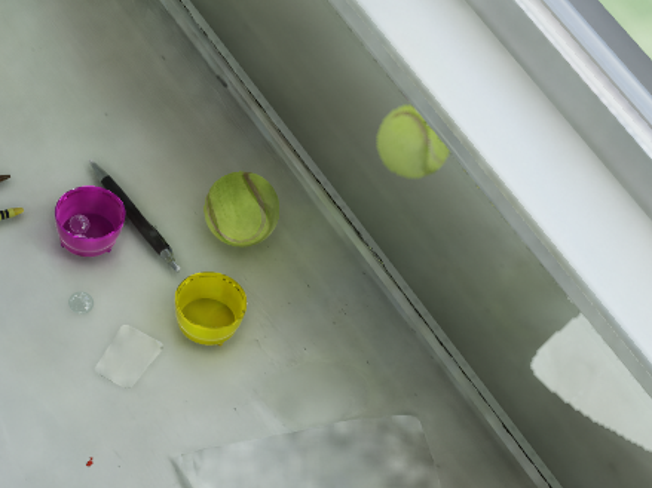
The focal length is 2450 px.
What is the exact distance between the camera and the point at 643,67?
6.190 ft

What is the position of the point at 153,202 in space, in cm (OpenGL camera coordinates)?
(-14.7, 3.5, -208.9)

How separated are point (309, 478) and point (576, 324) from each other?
0.842ft

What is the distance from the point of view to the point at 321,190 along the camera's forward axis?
83.18 inches

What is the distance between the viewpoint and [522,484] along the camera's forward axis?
1963mm

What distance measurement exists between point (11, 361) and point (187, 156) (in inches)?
10.61

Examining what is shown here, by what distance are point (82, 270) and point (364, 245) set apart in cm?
24.0

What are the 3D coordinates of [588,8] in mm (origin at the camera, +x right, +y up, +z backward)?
(203, 183, -1919)

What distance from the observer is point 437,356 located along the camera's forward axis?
203.0cm

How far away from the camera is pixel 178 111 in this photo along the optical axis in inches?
84.92

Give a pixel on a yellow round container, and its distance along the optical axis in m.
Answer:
(207, 312), 2.018 m

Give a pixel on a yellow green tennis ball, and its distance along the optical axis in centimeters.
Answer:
[247,206], 202.5 centimeters

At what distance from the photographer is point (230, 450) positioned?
6.364 ft

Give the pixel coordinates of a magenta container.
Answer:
(95, 211)

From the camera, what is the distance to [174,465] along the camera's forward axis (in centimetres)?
192.7

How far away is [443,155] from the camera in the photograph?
191.4 centimetres
